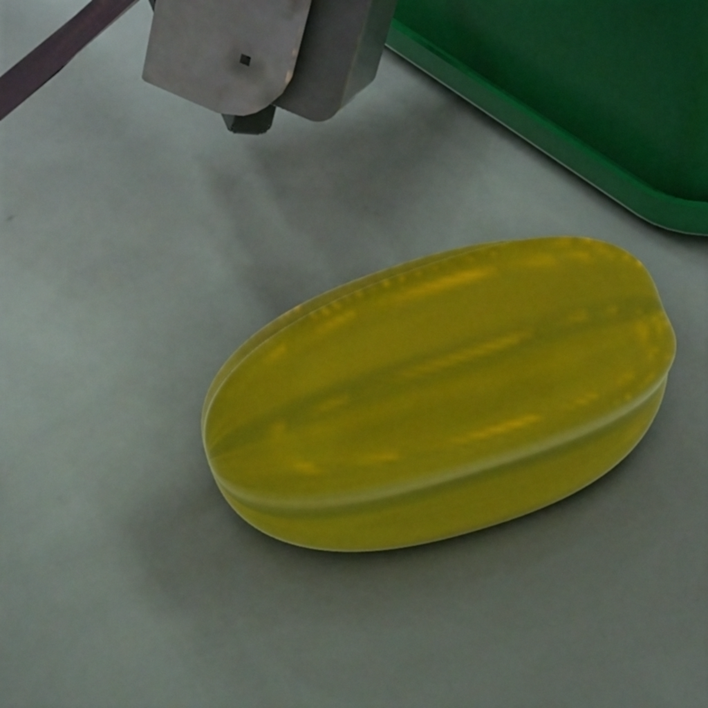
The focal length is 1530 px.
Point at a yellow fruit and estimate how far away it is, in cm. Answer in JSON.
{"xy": [458, 401], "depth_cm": 31.0}
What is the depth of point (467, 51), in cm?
47.8
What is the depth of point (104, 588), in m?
0.336
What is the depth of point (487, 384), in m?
0.311
